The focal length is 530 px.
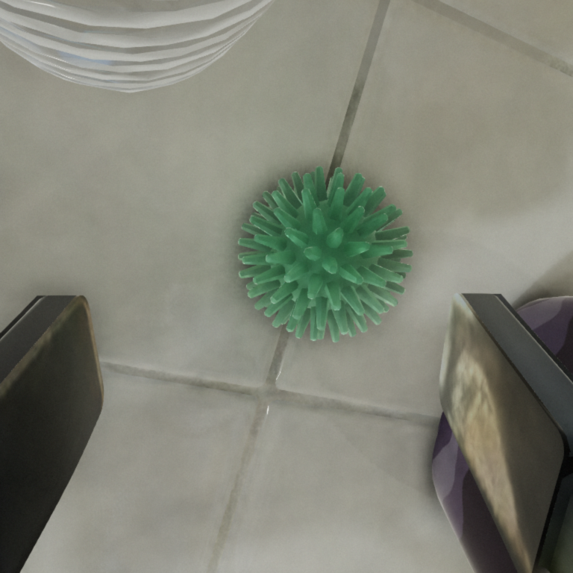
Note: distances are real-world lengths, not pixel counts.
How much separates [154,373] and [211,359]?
15 mm

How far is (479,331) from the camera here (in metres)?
0.07

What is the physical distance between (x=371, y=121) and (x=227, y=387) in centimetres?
8.1

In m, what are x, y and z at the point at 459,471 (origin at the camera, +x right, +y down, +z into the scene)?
(0.051, 0.054, 0.155)

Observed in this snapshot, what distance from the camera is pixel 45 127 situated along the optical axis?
0.389 feet

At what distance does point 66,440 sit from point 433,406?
0.394 ft

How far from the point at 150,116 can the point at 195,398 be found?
7.3cm

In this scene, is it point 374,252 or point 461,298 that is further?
point 374,252

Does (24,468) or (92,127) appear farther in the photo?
(92,127)

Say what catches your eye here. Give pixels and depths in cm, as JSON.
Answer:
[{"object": "small green spiky ball", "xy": [318, 232], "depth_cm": 11.1}]

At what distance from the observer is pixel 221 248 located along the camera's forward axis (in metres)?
0.14

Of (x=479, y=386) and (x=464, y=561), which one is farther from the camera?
(x=464, y=561)

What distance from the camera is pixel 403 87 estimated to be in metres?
0.14

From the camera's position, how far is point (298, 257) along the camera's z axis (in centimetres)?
11.3

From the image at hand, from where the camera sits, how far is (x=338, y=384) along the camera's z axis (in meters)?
0.15

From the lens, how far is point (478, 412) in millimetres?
73

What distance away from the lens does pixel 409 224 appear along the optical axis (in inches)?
5.88

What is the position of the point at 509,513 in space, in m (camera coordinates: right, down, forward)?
(0.027, 0.027, 0.064)
